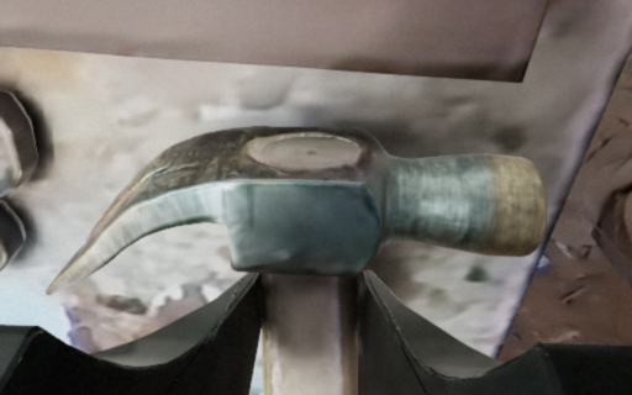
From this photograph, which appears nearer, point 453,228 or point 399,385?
point 399,385

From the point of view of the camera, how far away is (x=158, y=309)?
0.685ft

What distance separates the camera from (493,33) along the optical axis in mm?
91

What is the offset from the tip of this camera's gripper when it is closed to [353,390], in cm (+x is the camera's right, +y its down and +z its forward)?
(1.5, 4.6, 1.2)

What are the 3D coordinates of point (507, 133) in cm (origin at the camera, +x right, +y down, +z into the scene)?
(6.7, -2.2, 15.4)

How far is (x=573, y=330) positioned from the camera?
1260 millimetres

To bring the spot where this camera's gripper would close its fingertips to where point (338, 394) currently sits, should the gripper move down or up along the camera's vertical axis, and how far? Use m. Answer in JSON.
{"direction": "down", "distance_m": 0.046}

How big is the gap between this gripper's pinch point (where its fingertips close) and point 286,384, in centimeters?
4.4

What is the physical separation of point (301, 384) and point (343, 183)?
8.4 cm

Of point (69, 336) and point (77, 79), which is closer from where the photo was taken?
point (77, 79)

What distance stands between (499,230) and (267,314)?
0.073 m

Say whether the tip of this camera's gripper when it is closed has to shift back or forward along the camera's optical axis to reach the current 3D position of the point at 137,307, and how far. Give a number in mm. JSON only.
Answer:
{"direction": "forward", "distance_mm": 65}

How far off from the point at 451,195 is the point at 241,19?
6.2cm

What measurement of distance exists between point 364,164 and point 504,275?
11.6 centimetres

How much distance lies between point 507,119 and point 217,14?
0.106 metres

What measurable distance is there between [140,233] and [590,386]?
0.101m

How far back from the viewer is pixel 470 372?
0.209 ft

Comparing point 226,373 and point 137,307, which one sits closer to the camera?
point 226,373

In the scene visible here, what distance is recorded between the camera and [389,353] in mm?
95

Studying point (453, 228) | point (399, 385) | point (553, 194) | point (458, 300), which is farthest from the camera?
point (458, 300)

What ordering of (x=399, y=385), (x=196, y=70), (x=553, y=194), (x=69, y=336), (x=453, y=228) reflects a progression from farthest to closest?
(x=69, y=336) → (x=553, y=194) → (x=196, y=70) → (x=453, y=228) → (x=399, y=385)

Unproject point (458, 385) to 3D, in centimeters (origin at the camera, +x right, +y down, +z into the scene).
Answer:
(1.7, 2.2, 5.3)

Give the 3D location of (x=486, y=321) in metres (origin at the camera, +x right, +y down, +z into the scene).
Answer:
(0.079, 0.058, 0.206)

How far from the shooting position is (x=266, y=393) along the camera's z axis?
0.164 m

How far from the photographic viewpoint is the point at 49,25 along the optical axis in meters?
0.094

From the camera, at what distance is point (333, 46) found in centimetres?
9.4

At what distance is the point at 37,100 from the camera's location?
154mm
